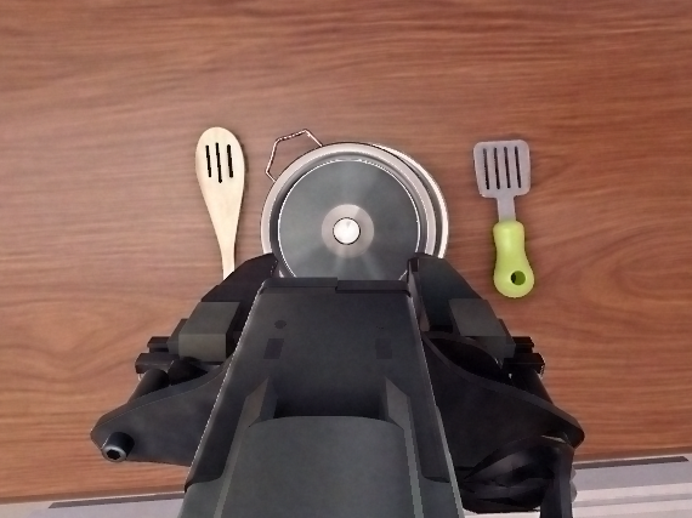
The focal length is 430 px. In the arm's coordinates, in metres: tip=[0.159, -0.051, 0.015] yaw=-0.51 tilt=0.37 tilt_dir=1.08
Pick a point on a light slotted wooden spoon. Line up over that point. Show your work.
Light slotted wooden spoon: pixel (228, 212)
Going straight down, the gripper lands at: (349, 251)
Gap right in the picture: about -0.078 m
Gap up in the picture: about 0.021 m
Picture right, in the arm's axes = (cos(yaw), sin(yaw)) = (cos(-0.51), sin(-0.51)) = (0.873, -0.488)
Picture up, in the arm's axes = (-sin(yaw), cos(yaw)) = (0.488, 0.873)
Move = gap right * picture right + gap up * picture up = -0.078 * (0.873, -0.488) + 0.021 * (0.488, 0.873) = (-0.058, 0.056) m
Goal = tip + move = (0.159, -0.051) + (-0.058, 0.056) = (0.101, 0.005) m
Length of the move = sqrt((-0.058)^2 + 0.056^2) = 0.081 m
Already lined up (within 0.02 m)? 0.081 >= 0.02, so no
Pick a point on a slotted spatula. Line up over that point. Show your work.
Slotted spatula: pixel (506, 249)
Going straight down, the gripper lands at: (349, 251)
Gap right in the picture: about 0.097 m
Gap up in the picture: about -0.002 m
Picture right, in the arm's axes = (cos(yaw), sin(yaw)) = (cos(-0.51), sin(-0.51)) = (0.873, -0.488)
Picture up, in the arm's axes = (-sin(yaw), cos(yaw)) = (0.488, 0.873)
Move = gap right * picture right + gap up * picture up = 0.097 * (0.873, -0.488) + (-0.002) * (0.488, 0.873) = (0.084, -0.049) m
Goal = tip + move = (0.159, -0.051) + (0.084, -0.049) = (0.243, -0.100) m
Length of the move = sqrt(0.084^2 + (-0.049)^2) = 0.097 m
Already lined up (within 0.02 m)? 0.097 >= 0.02, so no
